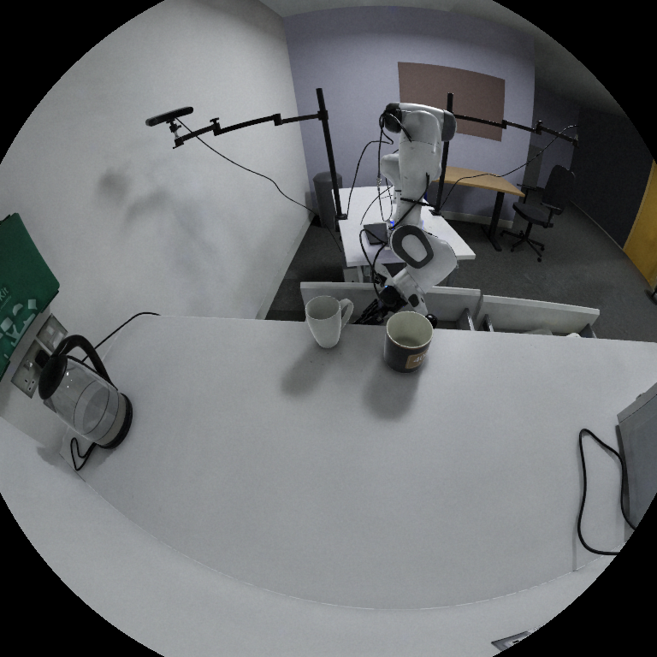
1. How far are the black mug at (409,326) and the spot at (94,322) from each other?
0.934 m
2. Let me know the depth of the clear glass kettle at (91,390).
0.360 m
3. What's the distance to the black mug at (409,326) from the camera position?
0.505 m
